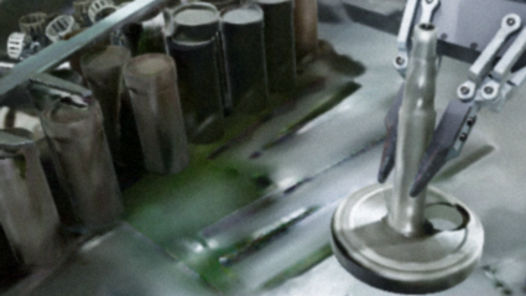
**How long is the cylinder at <92, 206> please? No need to be exact. Spell it out.**
ten centimetres

**Before the grasp: does the cylinder at <92, 206> fit within a 1.5 centimetres grip aperture? Answer yes or no.**
no

**For this image, determine the depth of the dark cylinder at <185, 27>. No need to be exact. Spell it out.**
fifty-five centimetres

**What is the true 3D distance from the dark cylinder at <185, 27> to the cylinder at <92, 206>? No need to be exact. Spell it out.**
sixteen centimetres

